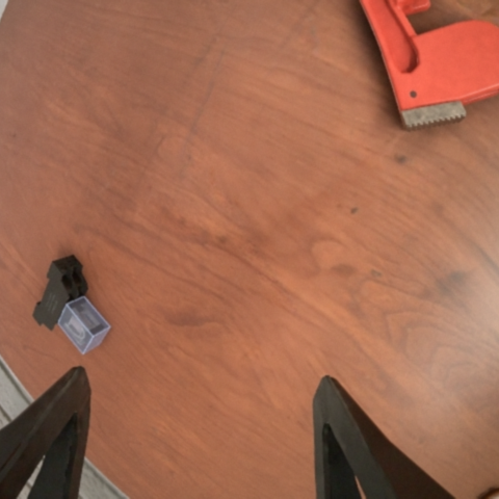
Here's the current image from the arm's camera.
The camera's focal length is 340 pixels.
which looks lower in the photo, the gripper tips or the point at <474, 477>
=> the point at <474, 477>
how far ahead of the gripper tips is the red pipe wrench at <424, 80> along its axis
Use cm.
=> 8.0 centimeters
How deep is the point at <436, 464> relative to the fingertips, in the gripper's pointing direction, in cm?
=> 1.0 centimeters
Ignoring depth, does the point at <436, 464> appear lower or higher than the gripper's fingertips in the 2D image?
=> lower
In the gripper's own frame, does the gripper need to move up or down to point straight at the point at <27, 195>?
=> down
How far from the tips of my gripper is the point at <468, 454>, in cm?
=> 19.5 centimeters
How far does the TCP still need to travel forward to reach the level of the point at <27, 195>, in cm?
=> 20.3 centimeters
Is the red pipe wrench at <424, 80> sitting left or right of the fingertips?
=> right
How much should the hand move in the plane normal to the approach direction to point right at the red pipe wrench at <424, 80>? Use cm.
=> right by 9.3 centimeters, up by 9.1 centimeters
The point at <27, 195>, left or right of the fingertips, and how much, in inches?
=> left by 6.9 inches
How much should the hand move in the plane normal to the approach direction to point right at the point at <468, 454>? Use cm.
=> right by 16.5 centimeters, down by 10.3 centimeters
